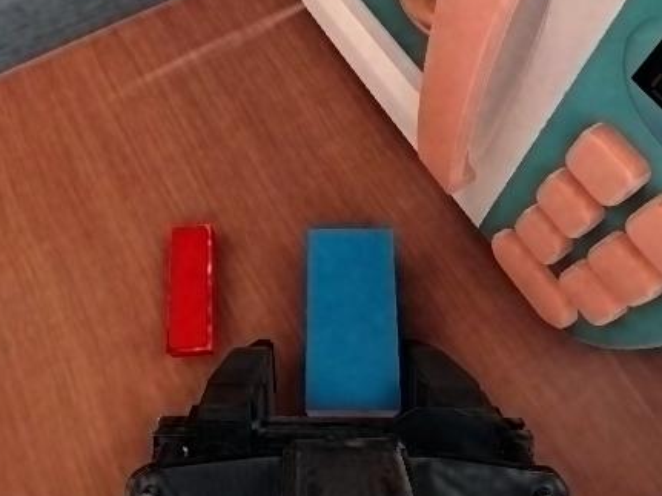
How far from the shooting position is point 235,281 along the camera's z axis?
0.727ft

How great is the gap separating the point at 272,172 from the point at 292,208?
0.018 metres

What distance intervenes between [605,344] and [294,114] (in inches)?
5.87

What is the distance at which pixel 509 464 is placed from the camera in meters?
0.138

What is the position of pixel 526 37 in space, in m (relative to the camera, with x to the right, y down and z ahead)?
(0.050, -0.054, 0.143)

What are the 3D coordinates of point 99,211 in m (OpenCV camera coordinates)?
(-0.095, -0.016, 0.232)

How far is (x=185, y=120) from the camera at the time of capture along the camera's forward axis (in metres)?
0.246

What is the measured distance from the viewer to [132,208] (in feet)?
0.761

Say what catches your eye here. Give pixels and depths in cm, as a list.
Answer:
- red toy brick (192,295): 20.7 cm
- blue toy (344,258): 19.4 cm

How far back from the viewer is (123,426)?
8.04 inches

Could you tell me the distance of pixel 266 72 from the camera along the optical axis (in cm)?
25.5

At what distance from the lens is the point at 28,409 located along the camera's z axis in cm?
20.6

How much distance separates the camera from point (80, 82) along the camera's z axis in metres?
0.253

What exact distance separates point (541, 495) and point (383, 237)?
0.090 m
